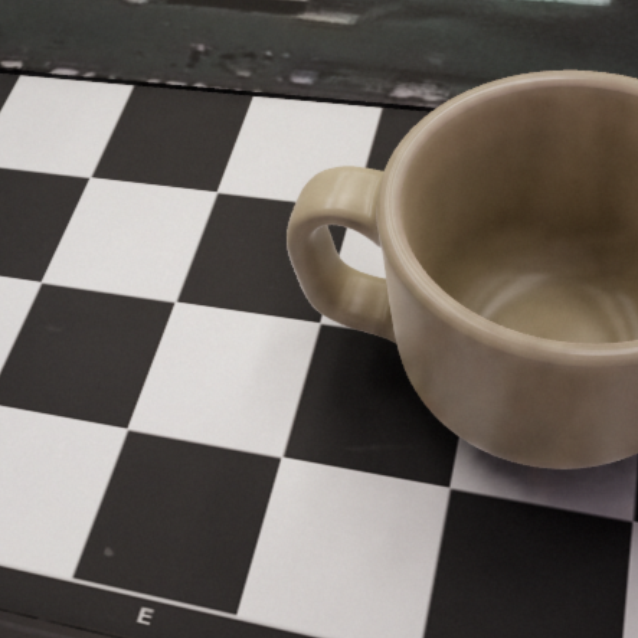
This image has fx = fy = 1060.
**What distance separates the surface at (451, 398) from the camera (centimetres)? Spell it out.**
nineteen centimetres

**Camera-wise, the beige cup at (549, 343) or the surface at (215, 437), which is closer?**
the beige cup at (549, 343)

**Who's farther from the camera here, the surface at (38, 621) or the surface at (0, 43)?**
the surface at (0, 43)

**Checking: how far is the surface at (530, 360) from my camera right now (centimetres)? Spell it out.**
seventeen centimetres

